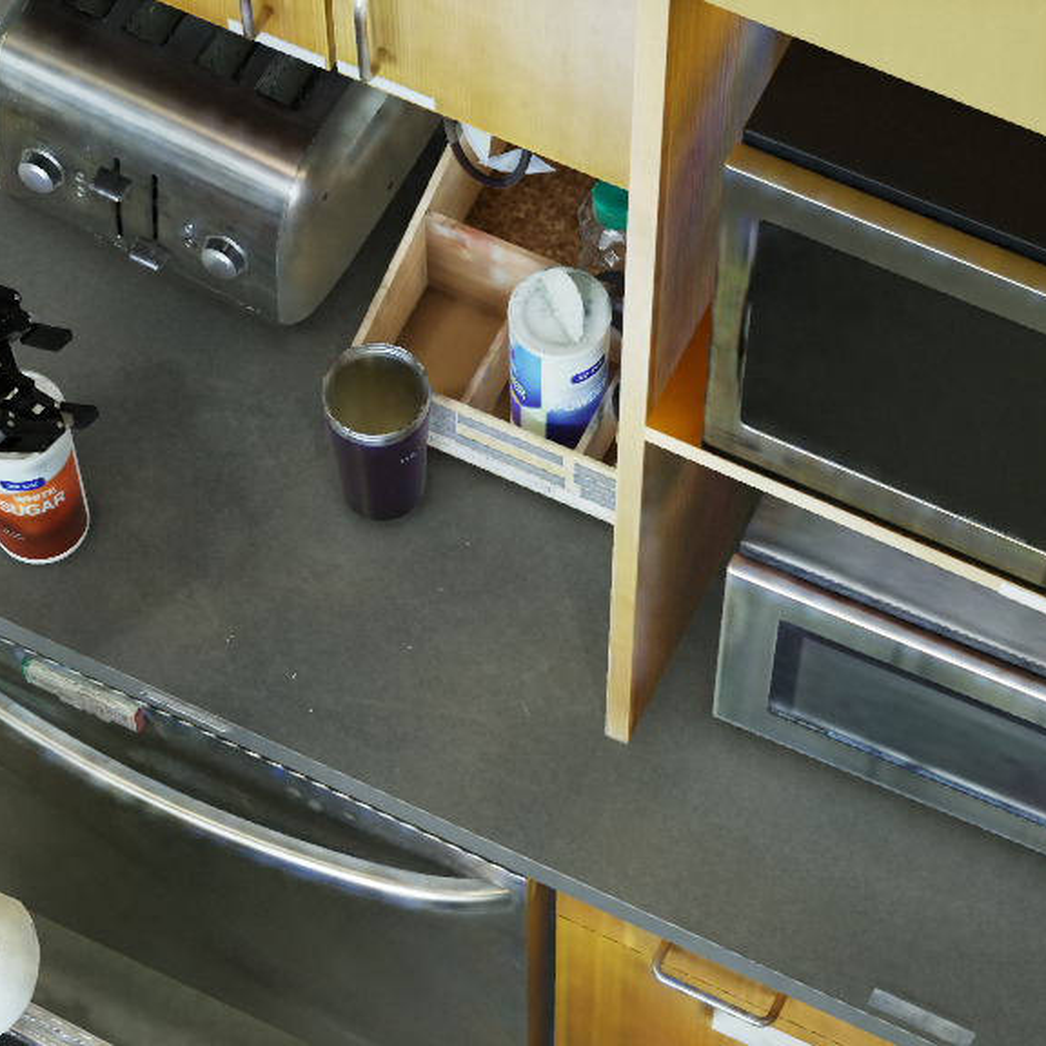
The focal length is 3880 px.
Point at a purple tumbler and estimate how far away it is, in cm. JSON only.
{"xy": [385, 451], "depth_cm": 292.8}
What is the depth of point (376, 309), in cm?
302.6
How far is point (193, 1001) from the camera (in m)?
3.787
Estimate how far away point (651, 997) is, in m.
3.130
